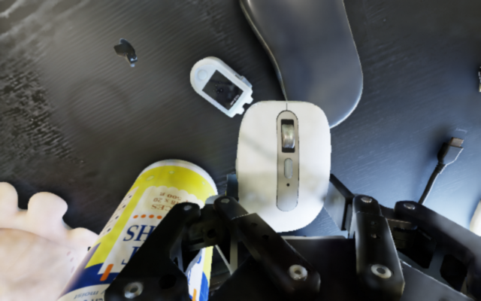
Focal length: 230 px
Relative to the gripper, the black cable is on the right.
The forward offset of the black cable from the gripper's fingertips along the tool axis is 0.110 metres.
